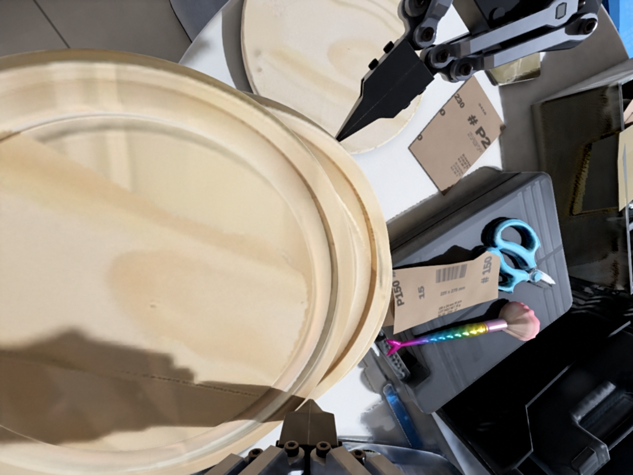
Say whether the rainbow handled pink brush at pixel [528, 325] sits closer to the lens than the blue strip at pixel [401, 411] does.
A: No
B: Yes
B: Yes
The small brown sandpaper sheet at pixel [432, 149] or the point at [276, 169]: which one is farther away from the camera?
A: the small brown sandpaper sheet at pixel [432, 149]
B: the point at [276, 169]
A: the small brown sandpaper sheet at pixel [432, 149]
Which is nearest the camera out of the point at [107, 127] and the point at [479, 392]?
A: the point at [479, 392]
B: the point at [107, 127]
B: the point at [107, 127]
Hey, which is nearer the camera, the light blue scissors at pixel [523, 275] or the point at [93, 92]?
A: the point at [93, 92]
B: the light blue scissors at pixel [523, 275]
A: the point at [93, 92]
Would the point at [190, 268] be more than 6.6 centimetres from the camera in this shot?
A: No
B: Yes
B: Yes
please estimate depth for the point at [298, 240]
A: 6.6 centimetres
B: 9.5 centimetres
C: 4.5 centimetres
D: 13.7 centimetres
D: 13.7 centimetres
